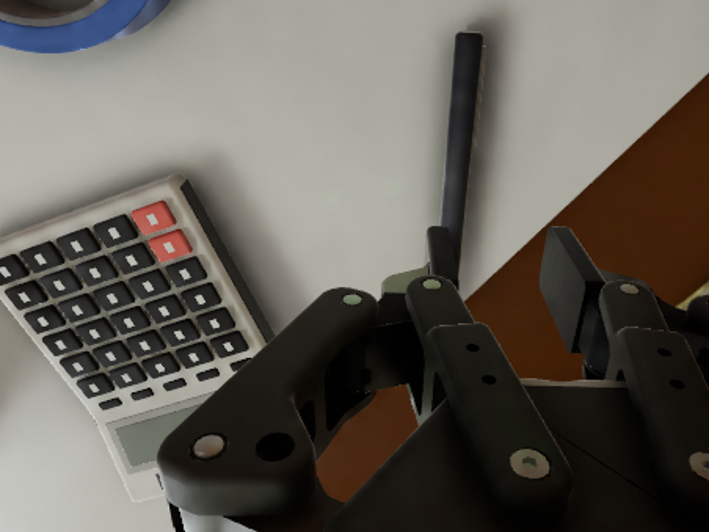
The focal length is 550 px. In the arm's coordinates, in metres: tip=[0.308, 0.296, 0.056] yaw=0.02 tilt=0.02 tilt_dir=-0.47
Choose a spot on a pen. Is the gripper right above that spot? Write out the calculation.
Pen: at (461, 79)
Going straight down, the gripper lands at: (469, 187)
Offset right in the image: about -0.008 m
Offset up in the image: about 0.044 m
Image right, in the arm's axes = (cos(yaw), sin(yaw)) = (cos(0.02), sin(0.02)) = (1.000, 0.020)
Image up, in the arm's axes = (-sin(yaw), cos(yaw)) = (-0.020, 1.000)
Move = offset right * image right + offset up * image up = -0.008 * (1.000, 0.020) + 0.044 * (-0.020, 1.000) = (-0.009, 0.044) m
Target = tip + move = (0.308, 0.296) + (-0.009, 0.044) = (0.299, 0.340) m
Length of the move = sqrt((-0.009)^2 + 0.044^2) = 0.045 m
Lined up (within 0.02 m)? 0.045 >= 0.02, so no
